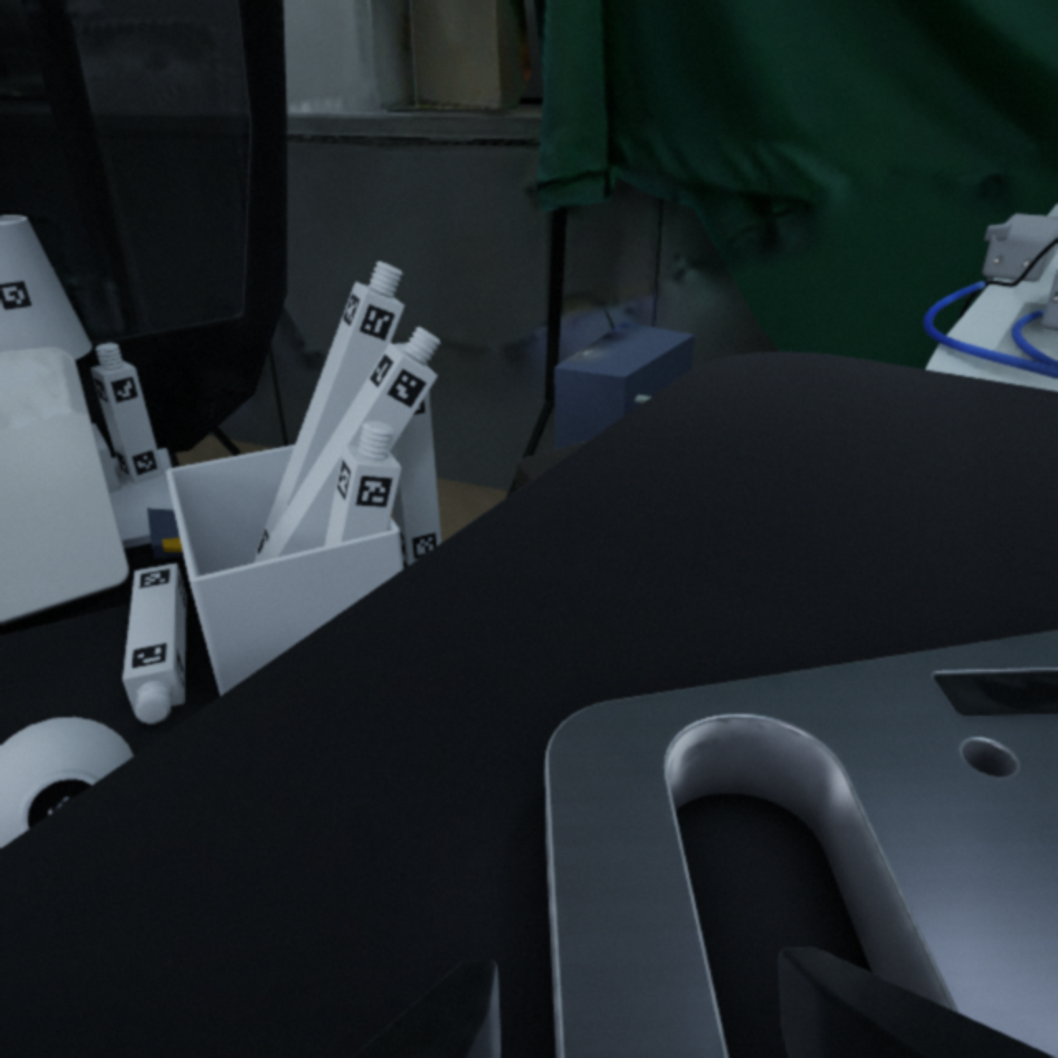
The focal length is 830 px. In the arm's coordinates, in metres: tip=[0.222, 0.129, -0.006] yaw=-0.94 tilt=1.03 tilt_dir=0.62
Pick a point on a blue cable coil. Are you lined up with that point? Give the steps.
Blue cable coil: pixel (1048, 369)
Spot straight below the gripper: (635, 1038)
Error right in the image ≈ 0.242 m
Error up in the image ≈ 0.319 m
Image right, in the arm's axes = (cos(yaw), sin(yaw)) = (cos(-0.94), sin(-0.94)) = (0.590, -0.808)
Image up, in the arm's axes = (-sin(yaw), cos(yaw)) = (0.808, 0.590)
Move = error right · image right + error up · image up = 0.242 · (0.590, -0.808) + 0.319 · (0.808, 0.590) = (0.401, -0.007) m
Target = tip + move = (0.222, 0.129) + (0.401, -0.007) = (0.623, 0.122) m
Length of the move = √(0.401² + (-0.007)²) = 0.401 m
Lined up (within 0.02 m)? 0.401 ≥ 0.02, so no
